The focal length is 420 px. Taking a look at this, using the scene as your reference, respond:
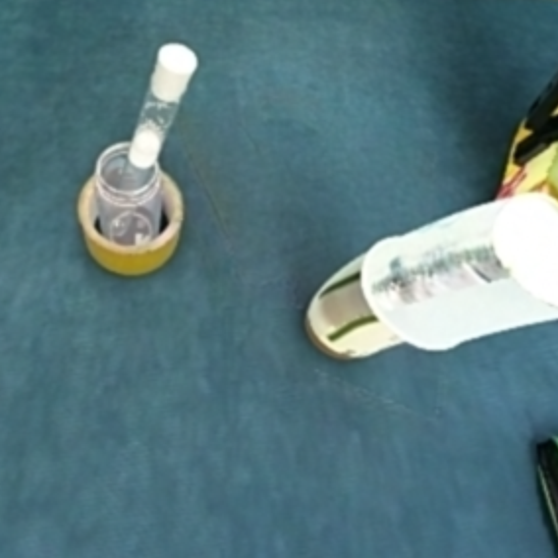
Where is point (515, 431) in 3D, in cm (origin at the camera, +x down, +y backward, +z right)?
(11.1, -44.1, 16.6)

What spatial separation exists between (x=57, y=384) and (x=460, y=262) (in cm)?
29.4

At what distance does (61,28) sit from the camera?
1.418ft

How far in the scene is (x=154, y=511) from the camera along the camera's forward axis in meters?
0.33

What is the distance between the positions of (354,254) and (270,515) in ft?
0.77

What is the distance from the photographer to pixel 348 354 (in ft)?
1.25

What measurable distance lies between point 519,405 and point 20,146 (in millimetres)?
513

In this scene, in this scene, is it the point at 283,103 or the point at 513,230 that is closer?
the point at 513,230

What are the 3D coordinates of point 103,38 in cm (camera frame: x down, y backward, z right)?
(-30.3, -44.5, -21.8)

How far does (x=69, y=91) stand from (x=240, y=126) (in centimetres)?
20.2

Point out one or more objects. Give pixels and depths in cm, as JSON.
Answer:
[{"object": "clear tube", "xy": [150, 136], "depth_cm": 23.9}, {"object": "yellow tape roll", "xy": [152, 252], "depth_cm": 33.6}, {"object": "bottle", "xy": [329, 329], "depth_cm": 35.7}, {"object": "white cup", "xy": [433, 279], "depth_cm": 25.3}]

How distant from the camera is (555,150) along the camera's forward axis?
0.48 metres

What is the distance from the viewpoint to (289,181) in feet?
1.50

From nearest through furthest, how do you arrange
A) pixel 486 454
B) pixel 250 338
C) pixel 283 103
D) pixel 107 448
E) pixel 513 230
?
1. pixel 513 230
2. pixel 107 448
3. pixel 250 338
4. pixel 486 454
5. pixel 283 103

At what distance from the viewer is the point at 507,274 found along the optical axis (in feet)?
0.74

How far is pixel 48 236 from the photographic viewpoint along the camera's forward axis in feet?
1.17

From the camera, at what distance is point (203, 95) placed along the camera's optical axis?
1.510 feet

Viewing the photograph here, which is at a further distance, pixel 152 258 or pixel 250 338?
pixel 250 338
